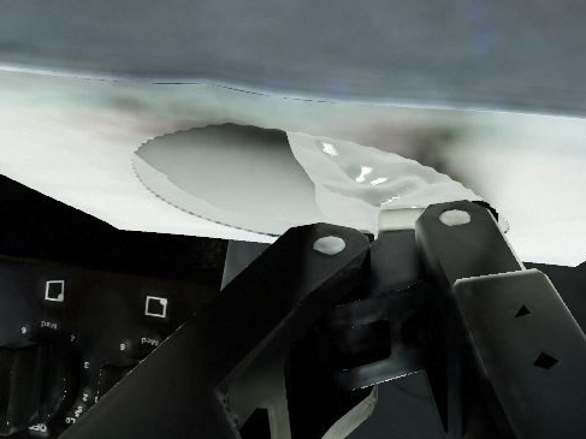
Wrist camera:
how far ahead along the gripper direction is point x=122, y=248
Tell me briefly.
Approximately 312 mm.
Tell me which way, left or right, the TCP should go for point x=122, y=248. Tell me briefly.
Point x=122, y=248? left.
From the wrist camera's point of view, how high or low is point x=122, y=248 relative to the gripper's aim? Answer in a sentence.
It's 205 mm down.
